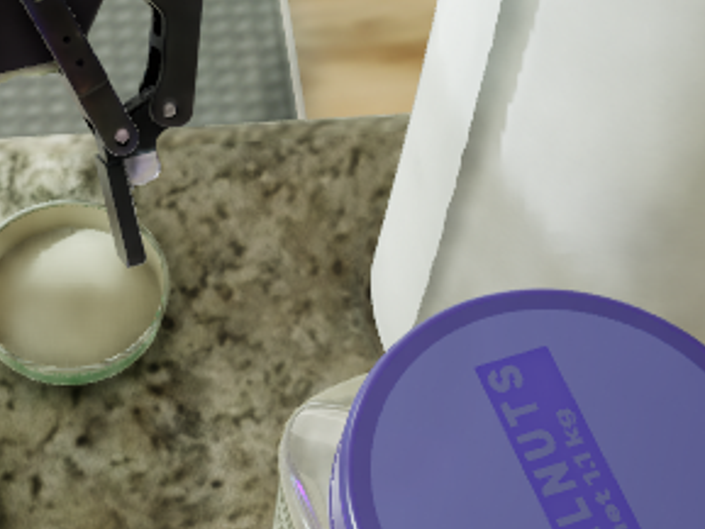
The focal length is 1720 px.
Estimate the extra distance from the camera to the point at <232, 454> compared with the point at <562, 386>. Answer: 17.0 centimetres
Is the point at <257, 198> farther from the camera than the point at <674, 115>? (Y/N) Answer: Y
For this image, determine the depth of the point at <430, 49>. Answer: 54.7 centimetres
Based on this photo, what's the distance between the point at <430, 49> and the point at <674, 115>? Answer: 10.6 centimetres
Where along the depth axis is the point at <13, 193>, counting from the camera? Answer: 66.8 centimetres
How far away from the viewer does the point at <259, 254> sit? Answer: 66.5 centimetres
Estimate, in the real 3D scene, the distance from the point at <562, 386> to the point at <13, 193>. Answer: 29.5 centimetres
